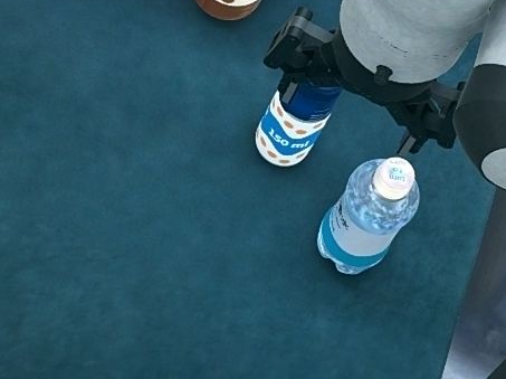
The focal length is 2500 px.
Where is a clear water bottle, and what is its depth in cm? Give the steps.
Location: (360, 226)
Edge pixels: (339, 199), (394, 236)
Size in pixels = √((394 − 339)² + (236 − 199)²) = 66 px
Real size ≈ 5.4 cm
Depth = focal length × real size / size in pixels = 2500 × 5.4 / 66 = 204.5 cm
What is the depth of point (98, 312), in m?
2.06
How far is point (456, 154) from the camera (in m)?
2.19
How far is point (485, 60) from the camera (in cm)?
156.0
